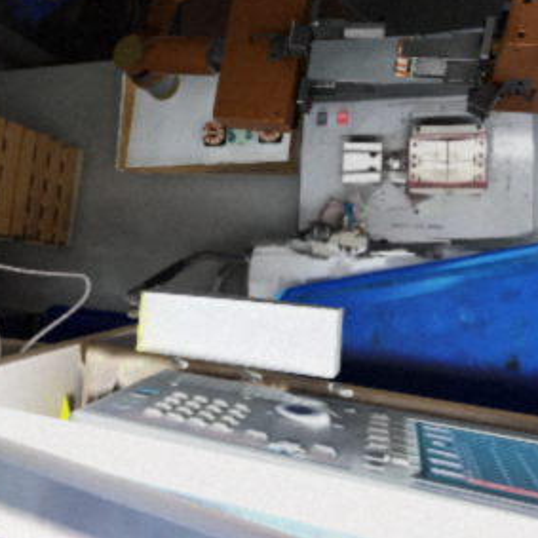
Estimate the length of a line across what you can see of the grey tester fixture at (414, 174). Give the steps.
Actual size: about 18.7 cm
Opposite edges: (412, 97), (417, 244)
Apparent size = sqrt((417 - 412)^2 + (244 - 97)^2) = 147 px
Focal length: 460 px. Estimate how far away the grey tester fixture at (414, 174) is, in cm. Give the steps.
Distance = focal length * actual size / apparent size = 460 * 18.7 / 147 = 58.5 cm
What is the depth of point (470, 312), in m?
0.55
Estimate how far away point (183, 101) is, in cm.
71.8
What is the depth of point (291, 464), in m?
0.25
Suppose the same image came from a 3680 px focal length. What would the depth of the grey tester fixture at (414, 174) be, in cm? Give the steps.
Distance = focal length * actual size / apparent size = 3680 * 18.7 / 147 = 468.1 cm
